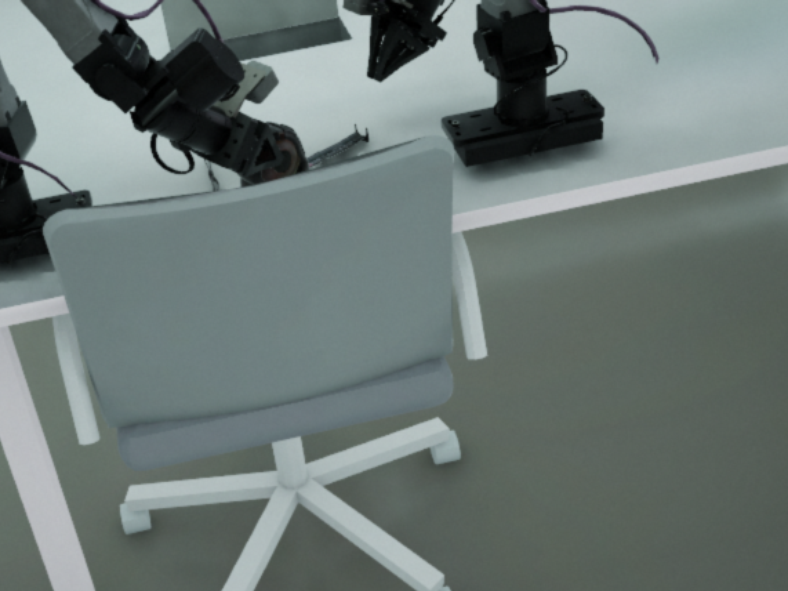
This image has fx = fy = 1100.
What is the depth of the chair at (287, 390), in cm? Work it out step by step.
Real size: about 50.3 cm
Endpoints: (74, 425), (448, 364)
Size in pixels = sqrt((448 - 74)^2 + (425 - 364)^2) = 379 px
Depth = focal length * real size / size in pixels = 1100 * 50.3 / 379 = 146.0 cm
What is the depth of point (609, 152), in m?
1.395
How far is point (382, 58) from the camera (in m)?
1.479
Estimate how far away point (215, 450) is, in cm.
147.5
